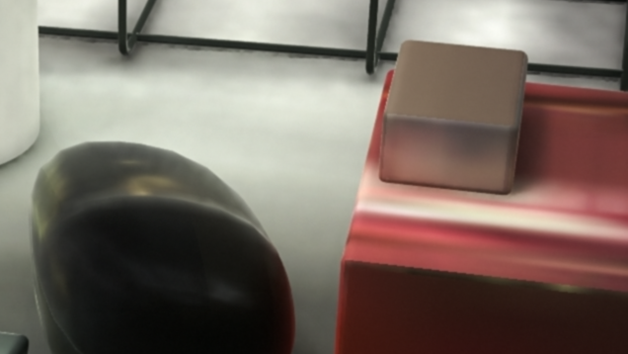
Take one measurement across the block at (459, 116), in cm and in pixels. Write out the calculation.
Real size: about 3.0 cm
Opposite edges: (385, 109), (520, 123)
Size in the image = sqrt((520 - 385)^2 + (123 - 109)^2) = 136 px
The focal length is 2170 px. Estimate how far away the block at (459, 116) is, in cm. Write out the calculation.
Distance from the camera = focal length * real size / size in the image = 2170 * 3.0 / 136 = 47.9 cm
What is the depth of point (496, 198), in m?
0.484
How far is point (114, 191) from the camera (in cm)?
51.3
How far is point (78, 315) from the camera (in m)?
0.501
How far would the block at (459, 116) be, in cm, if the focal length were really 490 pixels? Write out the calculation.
Distance from the camera = focal length * real size / size in the image = 490 * 3.0 / 136 = 10.8 cm
